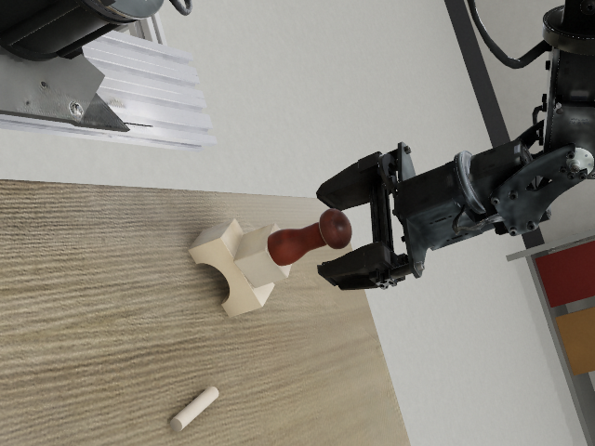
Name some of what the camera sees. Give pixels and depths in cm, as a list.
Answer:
- dark red wooden peg [291,250]: 57.8 cm
- cube [254,249]: 59.2 cm
- wooden round dowel [185,413]: 53.5 cm
- wooden block [223,236]: 59.7 cm

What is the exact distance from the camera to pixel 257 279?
603mm

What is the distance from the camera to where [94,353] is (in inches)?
19.50

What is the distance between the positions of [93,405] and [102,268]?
0.283 feet

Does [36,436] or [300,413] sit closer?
[36,436]

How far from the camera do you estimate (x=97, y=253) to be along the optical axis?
1.722 ft

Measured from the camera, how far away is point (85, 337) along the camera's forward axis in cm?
49.3

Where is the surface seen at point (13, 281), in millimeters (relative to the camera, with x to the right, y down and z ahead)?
(-151, 31, 460)

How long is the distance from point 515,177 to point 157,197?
0.800ft

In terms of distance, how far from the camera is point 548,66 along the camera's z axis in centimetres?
47.5

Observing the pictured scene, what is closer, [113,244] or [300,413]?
[113,244]

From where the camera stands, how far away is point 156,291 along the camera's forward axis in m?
0.563

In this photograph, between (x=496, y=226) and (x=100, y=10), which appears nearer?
(x=100, y=10)

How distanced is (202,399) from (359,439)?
0.741 ft

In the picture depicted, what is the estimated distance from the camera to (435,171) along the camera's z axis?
0.537m

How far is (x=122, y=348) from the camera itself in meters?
0.517

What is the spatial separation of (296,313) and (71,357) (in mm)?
264

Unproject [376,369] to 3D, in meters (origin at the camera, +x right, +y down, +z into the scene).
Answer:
(0.073, 0.137, 0.809)
